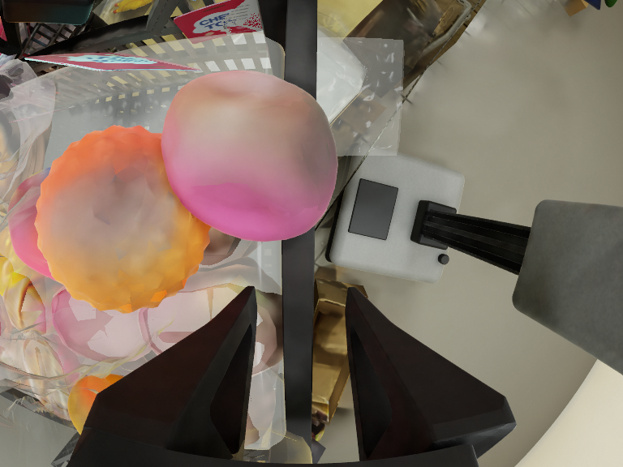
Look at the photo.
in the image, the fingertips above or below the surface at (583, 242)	below
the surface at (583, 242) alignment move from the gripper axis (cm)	32.4 to the right; 5.5 down
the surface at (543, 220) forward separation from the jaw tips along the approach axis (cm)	19.9
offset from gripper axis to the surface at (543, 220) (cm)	32.6 to the right; 7.0 down
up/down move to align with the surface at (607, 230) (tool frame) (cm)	2.5 down
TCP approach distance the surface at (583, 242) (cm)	11.6
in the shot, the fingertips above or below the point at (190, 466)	above
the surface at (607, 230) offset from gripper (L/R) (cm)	32.9 to the right
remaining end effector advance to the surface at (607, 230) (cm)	9.3
